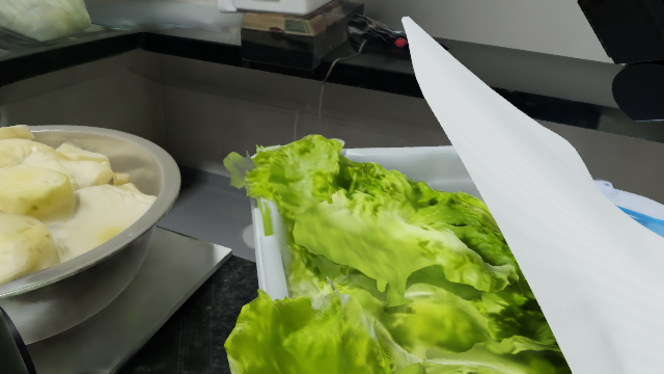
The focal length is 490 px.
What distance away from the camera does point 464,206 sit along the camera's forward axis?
0.474 metres

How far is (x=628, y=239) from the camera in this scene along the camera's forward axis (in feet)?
0.845

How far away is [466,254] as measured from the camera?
37.4 centimetres

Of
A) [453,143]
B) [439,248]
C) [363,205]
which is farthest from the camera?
[363,205]

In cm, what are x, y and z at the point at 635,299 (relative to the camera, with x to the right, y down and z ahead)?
(14.2, 5.3, 23.1)

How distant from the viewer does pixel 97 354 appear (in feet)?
1.367

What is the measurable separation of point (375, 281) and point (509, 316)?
114 millimetres

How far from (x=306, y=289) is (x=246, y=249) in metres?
1.911

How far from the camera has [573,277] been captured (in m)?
0.249

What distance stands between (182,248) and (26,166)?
0.661 feet

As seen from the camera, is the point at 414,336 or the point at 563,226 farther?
the point at 414,336

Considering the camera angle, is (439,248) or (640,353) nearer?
(640,353)

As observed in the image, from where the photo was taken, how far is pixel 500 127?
29.4 centimetres

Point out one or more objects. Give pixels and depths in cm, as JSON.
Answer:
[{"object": "green lettuce leaf", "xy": [410, 233], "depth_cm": 38.0}, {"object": "curved sheet", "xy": [557, 231], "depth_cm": 25.8}, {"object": "pale yellow chunk", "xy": [47, 189], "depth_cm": 36.6}]

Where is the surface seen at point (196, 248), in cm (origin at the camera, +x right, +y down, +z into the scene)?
(-15.3, 7.0, 56.1)

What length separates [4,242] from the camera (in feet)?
1.115

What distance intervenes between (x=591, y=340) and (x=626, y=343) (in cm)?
1.7

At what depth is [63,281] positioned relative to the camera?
0.357 m
